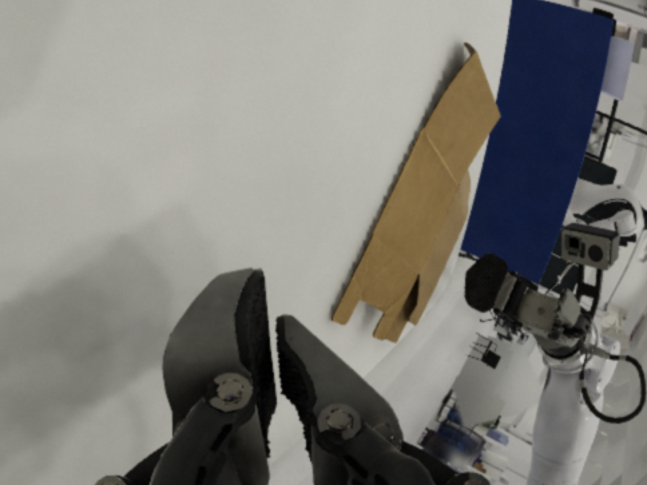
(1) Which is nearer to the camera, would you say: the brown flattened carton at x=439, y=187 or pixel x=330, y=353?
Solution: pixel x=330, y=353
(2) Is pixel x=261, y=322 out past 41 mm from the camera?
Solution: yes
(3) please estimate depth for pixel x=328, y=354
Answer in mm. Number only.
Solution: 100
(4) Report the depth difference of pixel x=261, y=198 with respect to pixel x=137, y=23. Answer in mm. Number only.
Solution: 67
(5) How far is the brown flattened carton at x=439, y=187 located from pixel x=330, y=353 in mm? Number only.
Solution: 217
